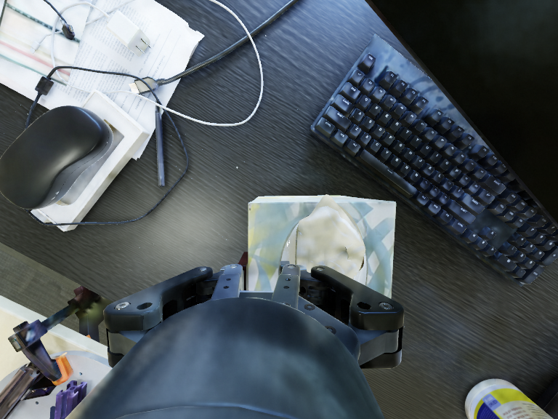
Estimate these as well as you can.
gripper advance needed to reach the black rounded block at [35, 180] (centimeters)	10.8
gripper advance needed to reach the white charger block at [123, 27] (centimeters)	13.5
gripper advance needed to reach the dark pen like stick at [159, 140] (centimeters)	15.8
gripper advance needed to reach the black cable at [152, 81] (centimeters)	15.3
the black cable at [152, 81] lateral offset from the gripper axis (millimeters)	left by 177
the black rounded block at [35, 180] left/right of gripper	left
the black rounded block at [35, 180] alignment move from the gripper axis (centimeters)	left by 31.8, then up by 7.6
